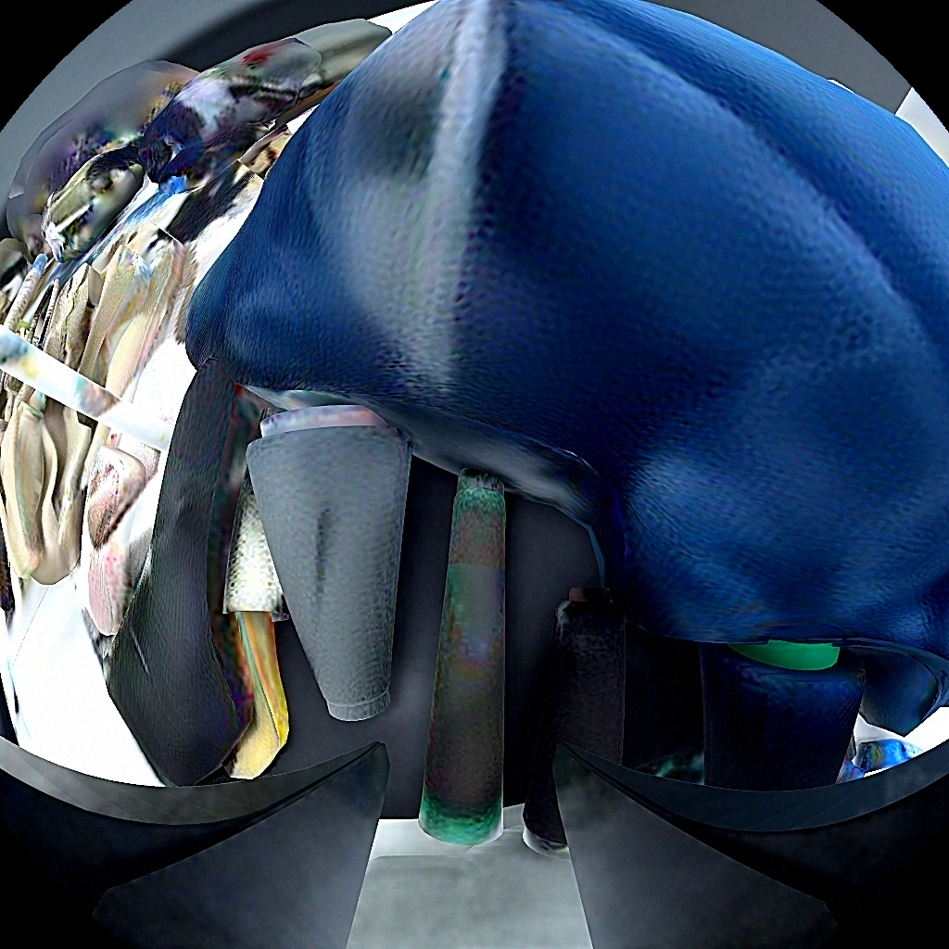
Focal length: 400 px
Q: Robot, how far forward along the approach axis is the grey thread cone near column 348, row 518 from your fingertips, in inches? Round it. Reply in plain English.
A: In the pointing direction, the distance still to close between the jaws and the grey thread cone near column 348, row 518 is 2 in.
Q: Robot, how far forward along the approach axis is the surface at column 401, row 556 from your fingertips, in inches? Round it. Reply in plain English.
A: In the pointing direction, the distance still to close between the jaws and the surface at column 401, row 556 is 3 in.
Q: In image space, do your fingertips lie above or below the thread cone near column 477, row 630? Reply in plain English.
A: In the picture, the fingertips are below the thread cone near column 477, row 630.
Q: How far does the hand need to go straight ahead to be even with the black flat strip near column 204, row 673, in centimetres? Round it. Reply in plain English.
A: Moving straight along its axis, the tool tip reaches the level of the black flat strip near column 204, row 673 after 3 cm.
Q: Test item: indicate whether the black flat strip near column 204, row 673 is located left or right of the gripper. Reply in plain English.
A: Aligning the TCP with the black flat strip near column 204, row 673 requires a shift to the left.
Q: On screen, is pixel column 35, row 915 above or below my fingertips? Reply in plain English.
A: Pixel column 35, row 915 appears below the fingertips in the image.
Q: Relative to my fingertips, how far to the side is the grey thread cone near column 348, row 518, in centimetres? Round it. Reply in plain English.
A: The horizontal offset in the image from the tool tip to the grey thread cone near column 348, row 518 is 4 cm to the left.
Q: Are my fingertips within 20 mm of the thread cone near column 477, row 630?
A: no
